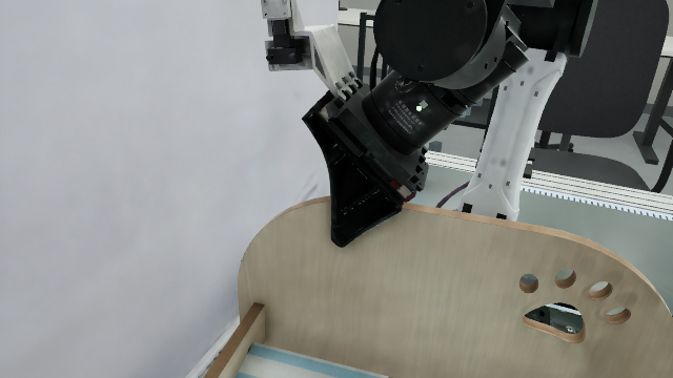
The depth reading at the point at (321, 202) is 39.3 cm.
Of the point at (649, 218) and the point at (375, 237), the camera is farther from the point at (649, 218).
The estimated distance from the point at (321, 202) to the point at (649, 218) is 78.7 cm.
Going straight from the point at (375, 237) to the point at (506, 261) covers 10.6 cm.
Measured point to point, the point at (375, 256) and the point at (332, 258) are 4.0 cm apart.
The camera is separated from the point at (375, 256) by 40.2 cm.
